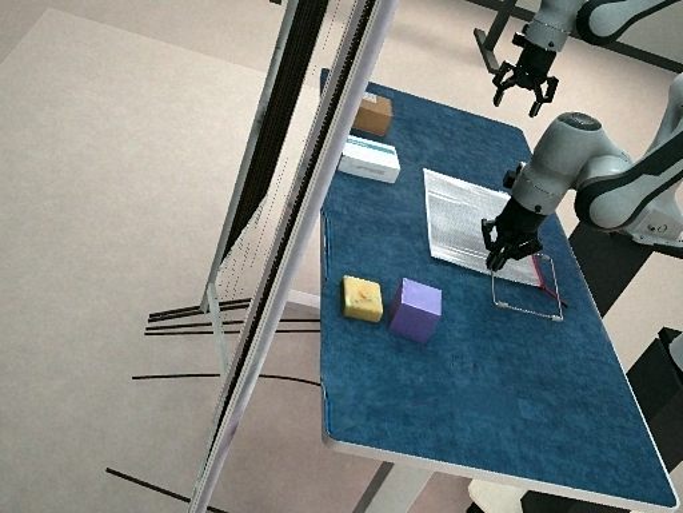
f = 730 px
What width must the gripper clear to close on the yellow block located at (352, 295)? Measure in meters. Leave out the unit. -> 0.07
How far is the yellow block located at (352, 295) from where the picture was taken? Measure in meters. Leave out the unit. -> 1.27
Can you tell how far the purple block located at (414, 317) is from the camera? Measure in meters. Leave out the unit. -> 1.25
